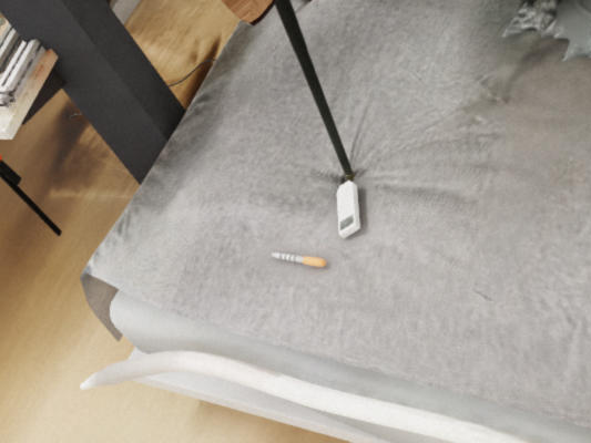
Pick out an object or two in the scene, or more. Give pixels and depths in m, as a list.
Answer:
- small white box (348,201): 3.062 m

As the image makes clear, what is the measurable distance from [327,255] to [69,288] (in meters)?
1.201

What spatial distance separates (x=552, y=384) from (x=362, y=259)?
0.529m

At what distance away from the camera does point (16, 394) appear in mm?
3880

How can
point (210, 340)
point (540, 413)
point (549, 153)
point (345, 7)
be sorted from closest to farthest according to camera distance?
point (540, 413), point (549, 153), point (210, 340), point (345, 7)

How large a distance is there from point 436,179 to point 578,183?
0.306m

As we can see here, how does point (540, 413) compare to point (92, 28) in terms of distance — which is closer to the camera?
point (540, 413)

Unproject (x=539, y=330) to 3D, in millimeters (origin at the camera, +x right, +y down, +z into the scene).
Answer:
(419, 188, 2651)

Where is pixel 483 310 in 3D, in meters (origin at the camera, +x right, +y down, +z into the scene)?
(0.333, 0.158, 2.733)

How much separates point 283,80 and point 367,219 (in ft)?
1.639

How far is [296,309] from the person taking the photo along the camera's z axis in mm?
2979

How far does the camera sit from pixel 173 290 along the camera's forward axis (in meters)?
3.162

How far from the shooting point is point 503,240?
110.36 inches

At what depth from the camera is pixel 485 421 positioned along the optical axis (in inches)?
107.59

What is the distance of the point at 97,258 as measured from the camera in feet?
11.043

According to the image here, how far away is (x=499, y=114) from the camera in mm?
2997

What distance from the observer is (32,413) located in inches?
150.01

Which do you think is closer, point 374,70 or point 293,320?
point 293,320
